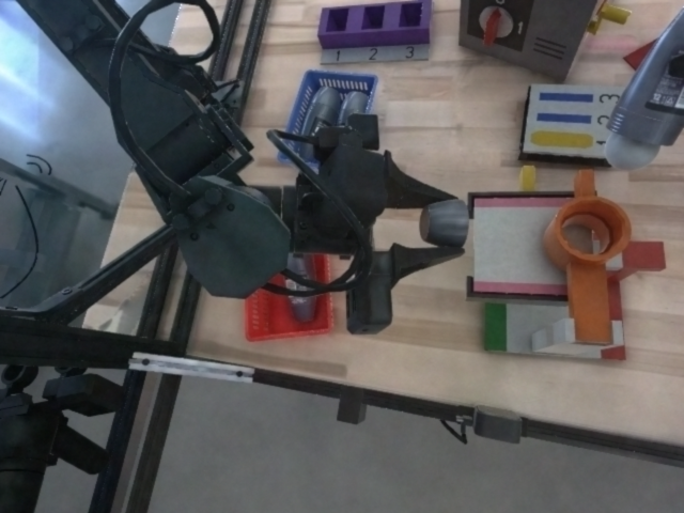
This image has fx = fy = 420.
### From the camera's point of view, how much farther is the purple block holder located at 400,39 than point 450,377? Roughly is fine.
13 centimeters

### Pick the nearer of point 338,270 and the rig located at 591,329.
The rig located at 591,329

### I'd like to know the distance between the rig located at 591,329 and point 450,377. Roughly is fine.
20 centimeters

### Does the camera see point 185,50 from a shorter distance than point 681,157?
Nope

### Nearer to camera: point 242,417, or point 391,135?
Point 391,135

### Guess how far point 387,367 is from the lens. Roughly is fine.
54 centimeters

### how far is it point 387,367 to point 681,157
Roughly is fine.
46 centimeters

